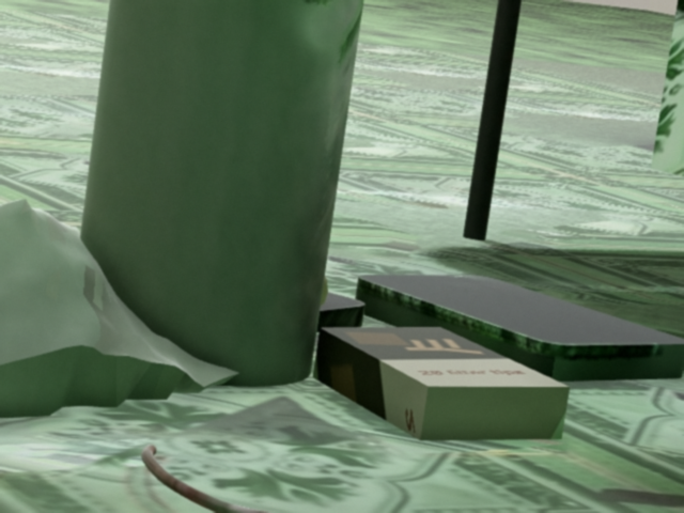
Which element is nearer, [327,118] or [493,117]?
[327,118]

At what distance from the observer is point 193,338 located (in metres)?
0.941

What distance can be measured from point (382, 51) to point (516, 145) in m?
0.868

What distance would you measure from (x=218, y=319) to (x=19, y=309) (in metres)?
0.099

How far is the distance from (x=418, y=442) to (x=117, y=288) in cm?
13.7

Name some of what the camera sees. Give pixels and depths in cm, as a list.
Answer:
- reddish-brown cord [213, 507]: 74.7 cm
- small cardboard box [440, 402]: 90.4 cm

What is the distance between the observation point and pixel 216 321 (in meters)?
0.941

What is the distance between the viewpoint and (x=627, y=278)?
4.512 feet

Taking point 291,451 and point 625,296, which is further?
point 625,296

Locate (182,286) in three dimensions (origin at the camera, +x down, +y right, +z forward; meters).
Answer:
(0.012, -0.061, 0.938)

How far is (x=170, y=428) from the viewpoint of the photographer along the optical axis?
870 millimetres

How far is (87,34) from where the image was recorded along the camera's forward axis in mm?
2511

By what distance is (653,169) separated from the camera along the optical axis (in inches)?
77.88

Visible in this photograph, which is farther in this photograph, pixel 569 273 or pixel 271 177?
pixel 569 273

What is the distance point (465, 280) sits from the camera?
1183 millimetres

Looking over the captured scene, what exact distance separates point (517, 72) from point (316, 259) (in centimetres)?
190.2

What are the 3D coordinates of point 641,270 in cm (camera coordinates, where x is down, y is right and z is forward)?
(0.8, 17.4, 141.1)

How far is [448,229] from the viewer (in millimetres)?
1470
